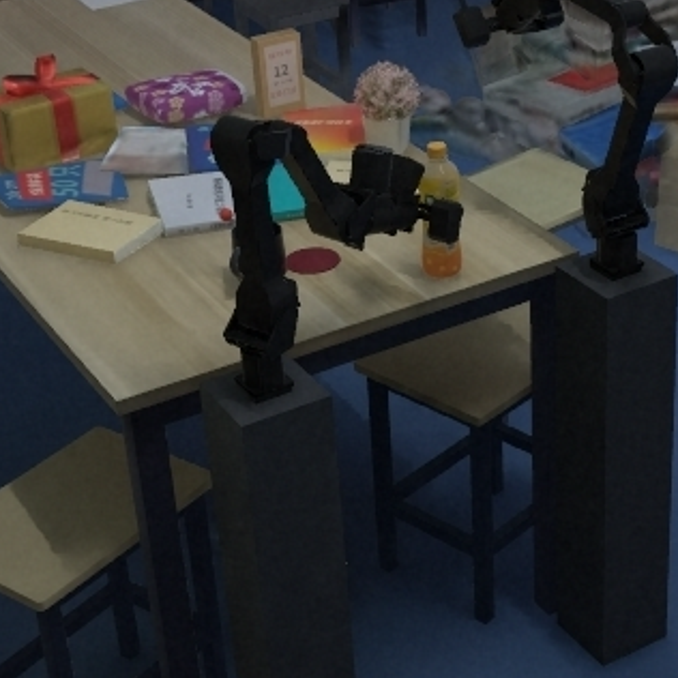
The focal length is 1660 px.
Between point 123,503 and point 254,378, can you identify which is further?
point 123,503

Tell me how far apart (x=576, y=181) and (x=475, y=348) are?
73.1cm

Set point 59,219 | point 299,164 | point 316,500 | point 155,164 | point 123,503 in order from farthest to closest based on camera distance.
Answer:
point 155,164, point 59,219, point 123,503, point 316,500, point 299,164

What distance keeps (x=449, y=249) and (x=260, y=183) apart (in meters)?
0.471

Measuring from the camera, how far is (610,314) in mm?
2536

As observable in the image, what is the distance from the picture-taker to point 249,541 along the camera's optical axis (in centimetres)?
239.6

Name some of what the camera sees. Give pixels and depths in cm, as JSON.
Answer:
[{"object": "gift box", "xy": [82, 110], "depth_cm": 307.8}, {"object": "stool", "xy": [492, 376], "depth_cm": 286.1}, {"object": "potted pink flowers", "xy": [389, 101], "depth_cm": 295.9}, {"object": "silvery white packet", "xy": [123, 155], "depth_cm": 303.4}]

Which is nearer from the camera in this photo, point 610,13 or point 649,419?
point 610,13

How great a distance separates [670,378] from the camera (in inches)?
104.84

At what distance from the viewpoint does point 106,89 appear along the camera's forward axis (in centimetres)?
308.5

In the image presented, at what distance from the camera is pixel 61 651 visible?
2.503 m

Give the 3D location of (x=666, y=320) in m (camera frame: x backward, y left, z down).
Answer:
(-2.602, -0.519, -0.029)

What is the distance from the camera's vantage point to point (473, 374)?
2871 mm

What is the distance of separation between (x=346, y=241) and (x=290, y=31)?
0.949 meters

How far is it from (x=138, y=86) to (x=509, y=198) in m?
0.803

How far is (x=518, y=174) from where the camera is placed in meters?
3.572

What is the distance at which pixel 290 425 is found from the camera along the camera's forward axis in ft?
7.614

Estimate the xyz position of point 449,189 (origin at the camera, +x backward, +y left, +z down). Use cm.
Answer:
(-252.6, -16.8, -22.8)
